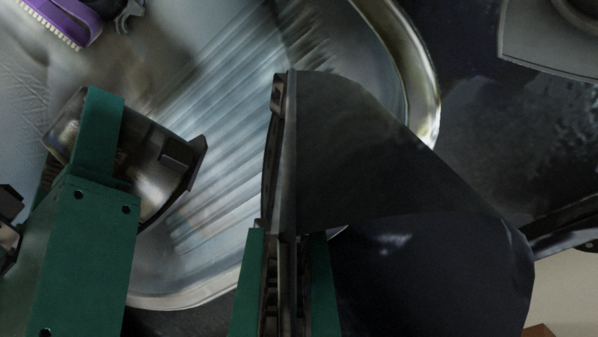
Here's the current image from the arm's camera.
| the purple brush at x=72, y=7 depth (from camera) (centimeters) | 56.8 |
| the point at x=30, y=291 depth (from camera) (centimeters) | 26.6 |
| the point at x=428, y=277 depth (from camera) (centimeters) | 22.6 |
| the point at x=518, y=226 depth (from camera) (centimeters) | 38.1 |
| the point at x=257, y=306 depth (from camera) (centimeters) | 11.7 |
